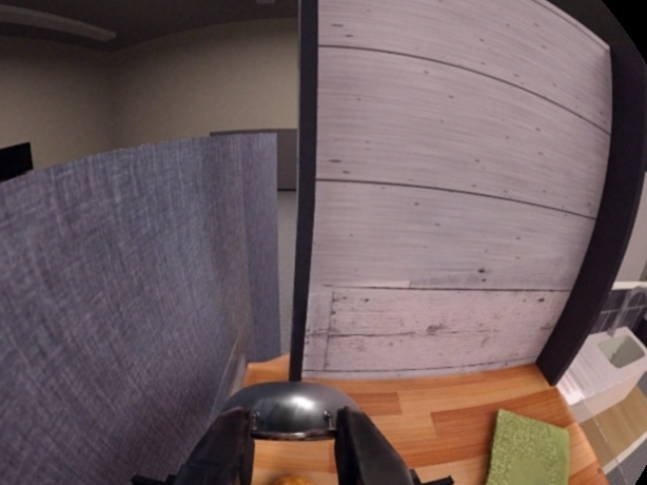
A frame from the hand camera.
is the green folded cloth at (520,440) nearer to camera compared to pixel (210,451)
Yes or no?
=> No
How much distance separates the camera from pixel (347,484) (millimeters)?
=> Roughly 62 mm
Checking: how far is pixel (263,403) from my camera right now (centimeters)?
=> Roughly 11.2 cm
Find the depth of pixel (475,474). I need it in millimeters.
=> Roughly 163 mm
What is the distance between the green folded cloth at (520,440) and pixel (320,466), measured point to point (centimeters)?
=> Roughly 20.1 cm
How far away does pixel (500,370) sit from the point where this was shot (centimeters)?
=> Roughly 28.3 cm
